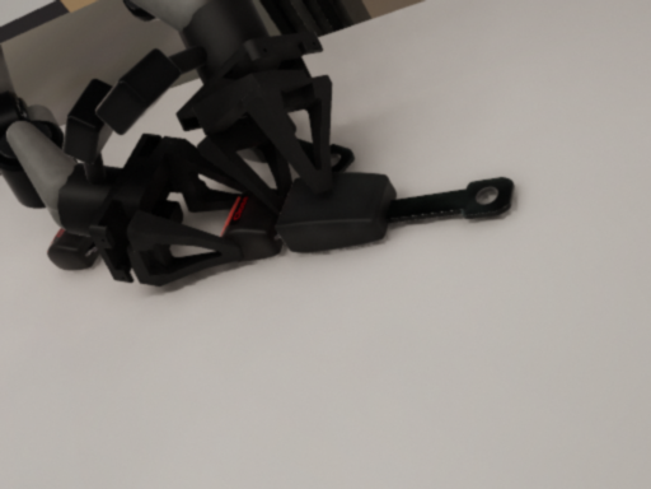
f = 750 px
The vector from the spot at pixel (319,345) to the black buckle receiver seen at (365,210) has a length of 92 mm.
The vector from the spot at pixel (87,144) to the spot at pixel (238,141) has a length of 102 mm.
The vector from the spot at pixel (22,403) to the spot at pixel (560,22) has a length of 499 mm.
The vector from the spot at pixel (457,456) to the spot at pixel (134,73) has a length of 280 mm.
Between the spot at pixel (22,403) and the black buckle receiver seen at (365,210), the one that lies farther from the camera is the spot at pixel (22,403).
The spot at pixel (560,22) has a depth from the camera of 553 mm.
Of the pair the spot at pixel (319,345) and the spot at pixel (457,456), the one farther out is the spot at pixel (319,345).
